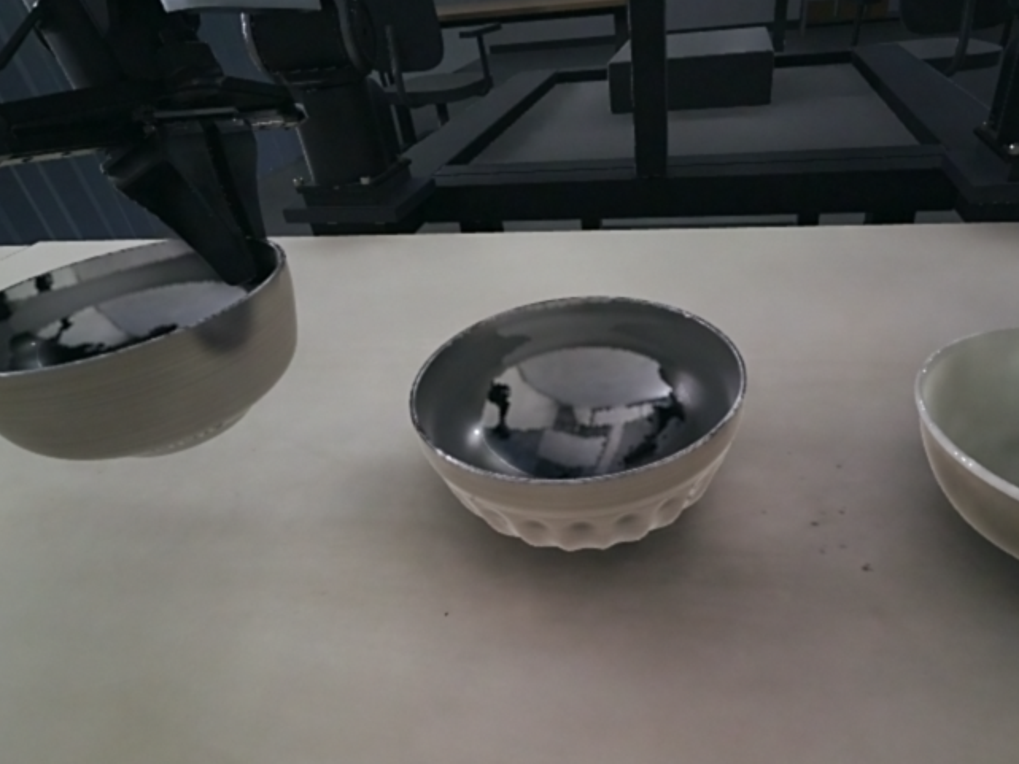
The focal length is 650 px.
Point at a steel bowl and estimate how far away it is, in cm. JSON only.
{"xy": [611, 436], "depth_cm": 31.9}
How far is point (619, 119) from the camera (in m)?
0.927
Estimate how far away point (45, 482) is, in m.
0.350
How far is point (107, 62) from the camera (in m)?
0.281
